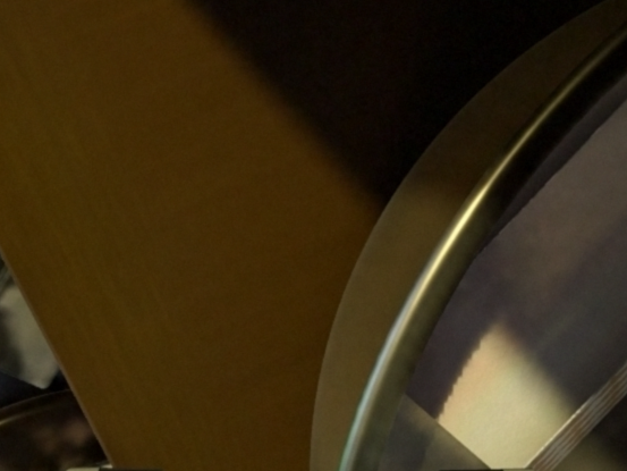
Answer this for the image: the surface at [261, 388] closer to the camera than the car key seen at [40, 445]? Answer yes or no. yes
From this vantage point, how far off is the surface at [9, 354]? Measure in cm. The depth is 29.8 cm.
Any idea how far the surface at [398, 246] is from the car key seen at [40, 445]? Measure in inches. Best guess: 8.1 in.
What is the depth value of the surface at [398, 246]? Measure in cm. Roughly 14.4 cm.
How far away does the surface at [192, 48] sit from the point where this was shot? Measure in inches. 7.1 in, roughly.
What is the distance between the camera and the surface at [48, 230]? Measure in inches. Looks like 7.0 in.
